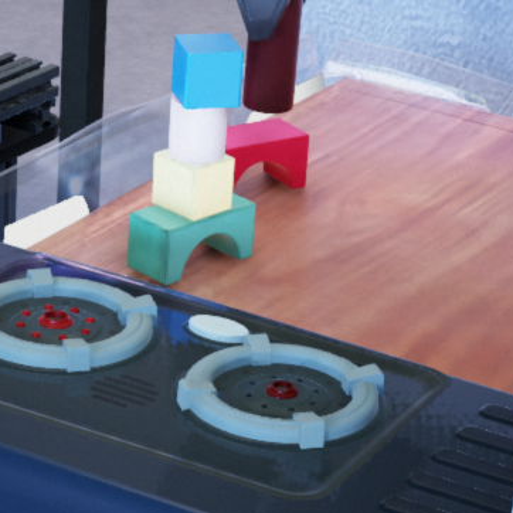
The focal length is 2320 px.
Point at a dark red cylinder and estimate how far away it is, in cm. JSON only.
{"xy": [278, 72], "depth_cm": 124.2}
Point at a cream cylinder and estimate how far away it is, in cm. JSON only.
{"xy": [189, 126], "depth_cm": 115.2}
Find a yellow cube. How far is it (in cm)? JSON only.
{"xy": [183, 186], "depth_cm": 116.1}
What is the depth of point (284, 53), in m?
1.238
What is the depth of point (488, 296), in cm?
117.6
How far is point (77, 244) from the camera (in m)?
1.209
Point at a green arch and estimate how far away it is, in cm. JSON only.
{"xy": [166, 245], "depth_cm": 115.7}
